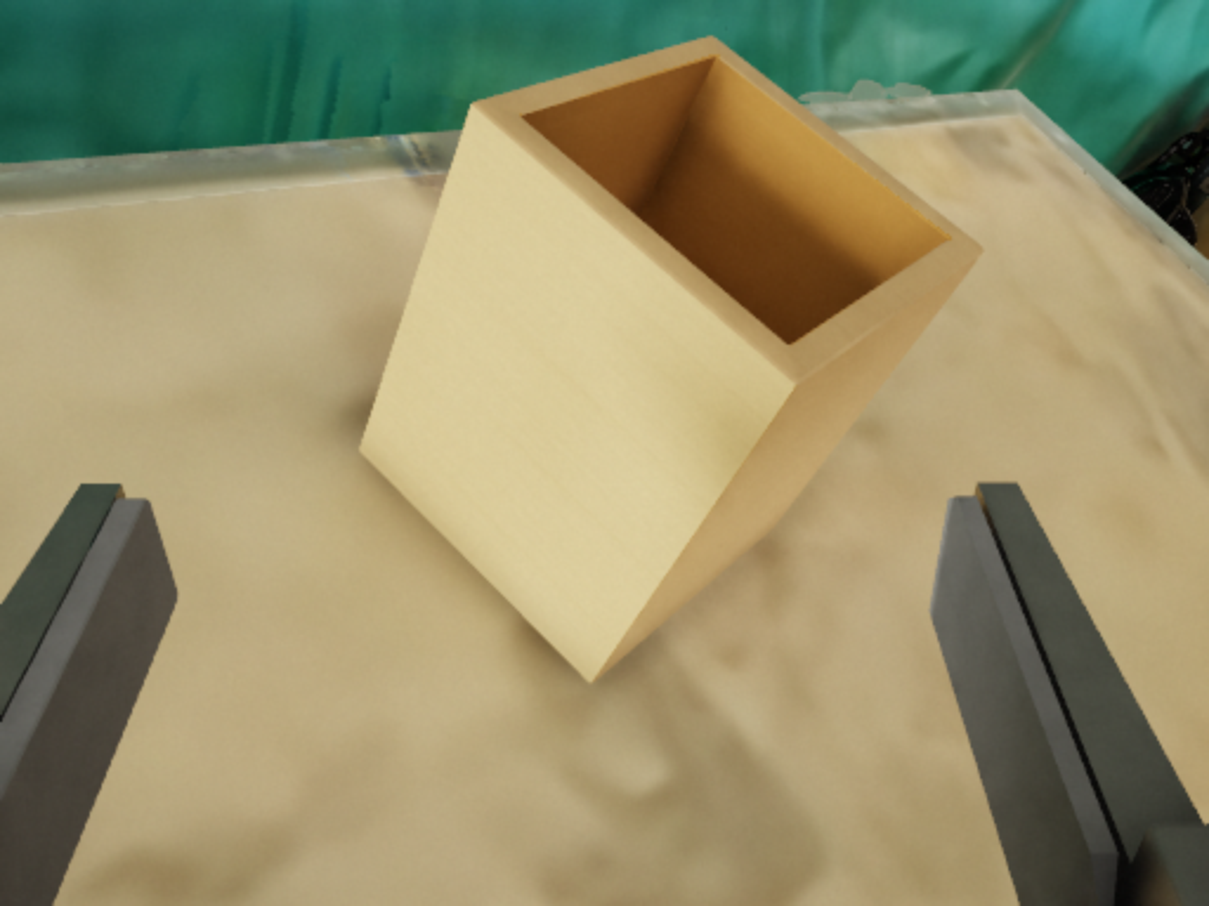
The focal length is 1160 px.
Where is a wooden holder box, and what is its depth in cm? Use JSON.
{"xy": [589, 477], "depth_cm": 23.2}
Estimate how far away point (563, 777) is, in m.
0.243
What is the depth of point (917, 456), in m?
0.358
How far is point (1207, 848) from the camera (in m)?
0.079
